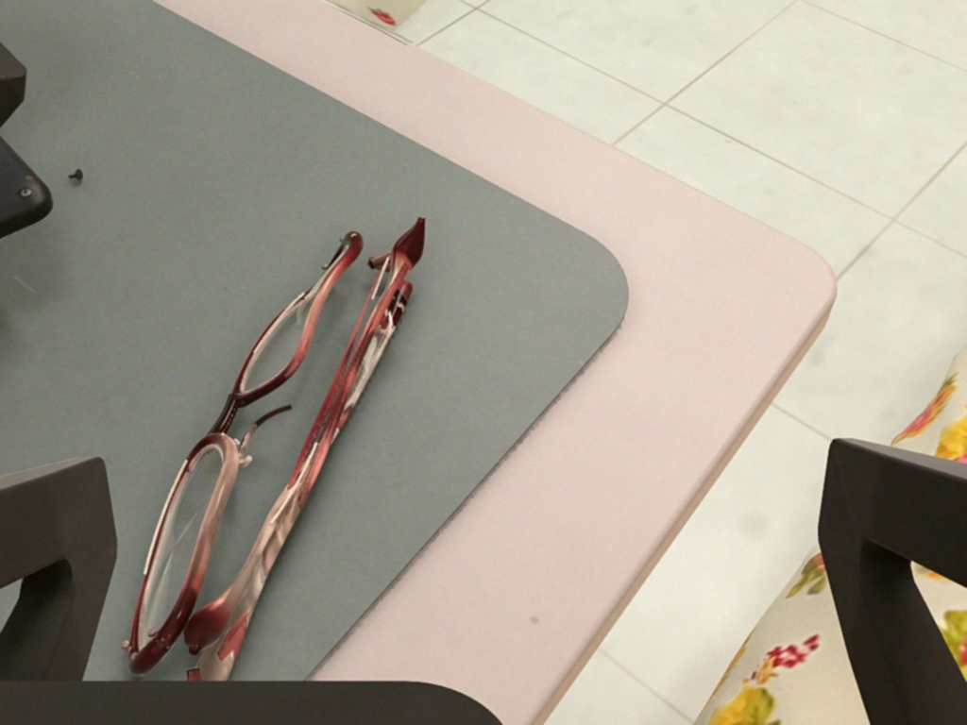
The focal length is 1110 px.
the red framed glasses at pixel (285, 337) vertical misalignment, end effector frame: Down: 40 mm.
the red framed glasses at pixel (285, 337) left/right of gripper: Left.
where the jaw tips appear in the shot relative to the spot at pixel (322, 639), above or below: Above.
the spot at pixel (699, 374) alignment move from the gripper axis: Right: 62 mm, down: 56 mm.
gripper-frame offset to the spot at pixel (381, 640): Left: 21 mm, down: 91 mm, forward: 89 mm.
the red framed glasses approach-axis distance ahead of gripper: 150 mm.
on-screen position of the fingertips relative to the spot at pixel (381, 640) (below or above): Above.
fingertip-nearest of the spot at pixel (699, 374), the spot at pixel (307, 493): The spot at pixel (307, 493).
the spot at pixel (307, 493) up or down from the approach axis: Down.
